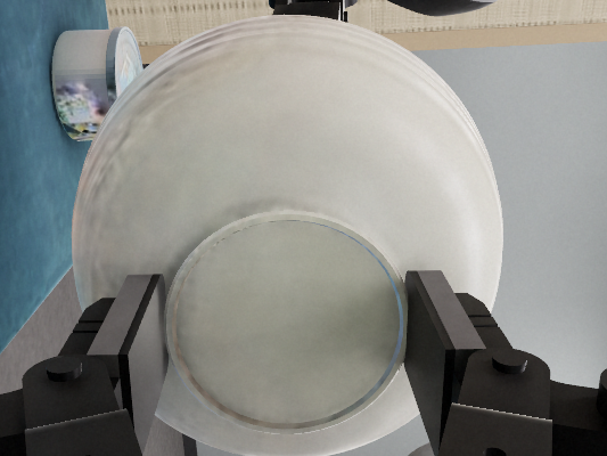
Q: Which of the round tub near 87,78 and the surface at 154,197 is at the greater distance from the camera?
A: The round tub near 87,78.
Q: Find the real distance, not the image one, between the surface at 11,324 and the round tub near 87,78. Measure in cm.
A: 22.6 cm.
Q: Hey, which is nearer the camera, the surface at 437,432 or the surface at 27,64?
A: The surface at 437,432.
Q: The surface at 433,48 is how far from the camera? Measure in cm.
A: 131.5 cm.
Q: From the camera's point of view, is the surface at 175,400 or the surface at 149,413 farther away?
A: The surface at 175,400.
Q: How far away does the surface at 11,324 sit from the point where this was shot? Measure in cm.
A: 56.1 cm.
